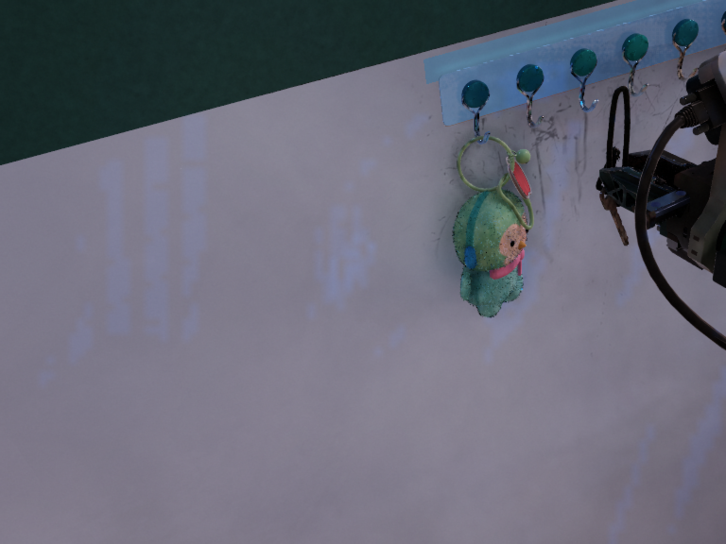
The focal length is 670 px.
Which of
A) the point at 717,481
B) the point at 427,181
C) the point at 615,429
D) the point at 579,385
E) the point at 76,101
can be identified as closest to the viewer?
the point at 76,101

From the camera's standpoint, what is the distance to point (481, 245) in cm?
49.5

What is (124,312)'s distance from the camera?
0.500 m

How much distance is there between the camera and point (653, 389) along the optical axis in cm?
74.3

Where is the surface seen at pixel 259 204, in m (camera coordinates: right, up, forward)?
(-0.075, 0.049, 0.487)

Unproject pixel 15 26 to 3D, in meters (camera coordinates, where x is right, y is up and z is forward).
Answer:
(-0.200, 0.141, 0.385)

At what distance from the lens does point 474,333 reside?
2.026ft

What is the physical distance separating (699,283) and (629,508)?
346mm

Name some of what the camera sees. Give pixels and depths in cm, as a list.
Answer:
- teal plush keychain (475, 237): 49.5 cm

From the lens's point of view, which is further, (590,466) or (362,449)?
(590,466)

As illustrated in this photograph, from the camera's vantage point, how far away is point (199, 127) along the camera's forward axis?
1.461 ft

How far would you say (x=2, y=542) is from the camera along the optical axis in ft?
1.906

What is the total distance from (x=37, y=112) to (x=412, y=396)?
39.9 centimetres

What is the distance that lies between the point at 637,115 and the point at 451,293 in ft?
0.692

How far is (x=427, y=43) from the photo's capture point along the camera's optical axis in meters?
0.462

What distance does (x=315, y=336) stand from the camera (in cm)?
56.5

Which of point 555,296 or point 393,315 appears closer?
point 393,315

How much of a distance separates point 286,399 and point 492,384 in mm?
208
